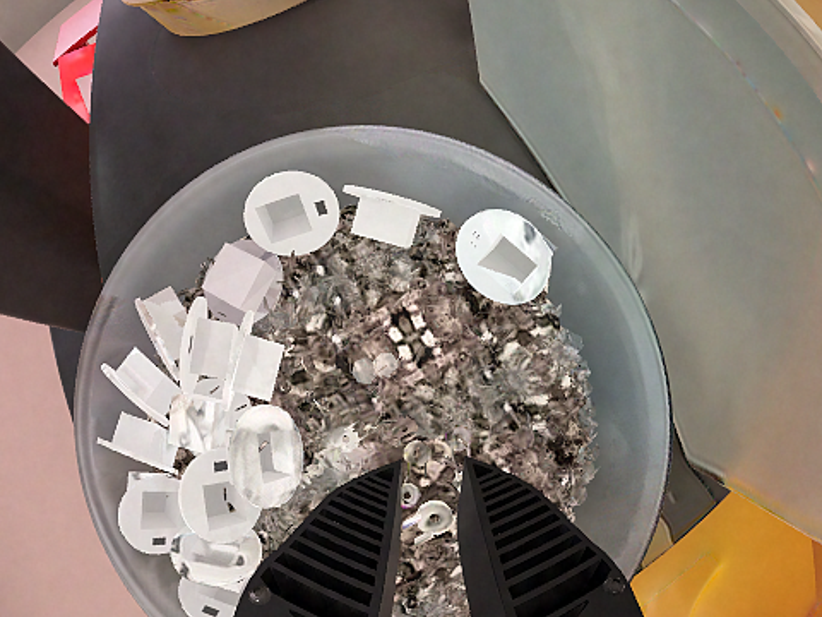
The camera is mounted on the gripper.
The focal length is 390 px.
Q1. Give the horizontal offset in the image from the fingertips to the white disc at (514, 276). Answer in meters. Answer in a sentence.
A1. For the fingers to line up with the white disc at (514, 276), the hand should shift 0.034 m to the right.

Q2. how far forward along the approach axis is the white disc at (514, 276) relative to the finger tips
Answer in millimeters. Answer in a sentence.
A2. In the gripper's forward direction, the gap from the tips to the white disc at (514, 276) measures 71 mm.

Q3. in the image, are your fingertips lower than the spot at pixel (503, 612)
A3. No.

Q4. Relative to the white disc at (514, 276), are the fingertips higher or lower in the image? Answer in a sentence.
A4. In the image, the fingertips appear lower than the white disc at (514, 276).

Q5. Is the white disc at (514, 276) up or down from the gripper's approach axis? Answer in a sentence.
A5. For pointing at the white disc at (514, 276), the required vertical shift in the tool frame is up.

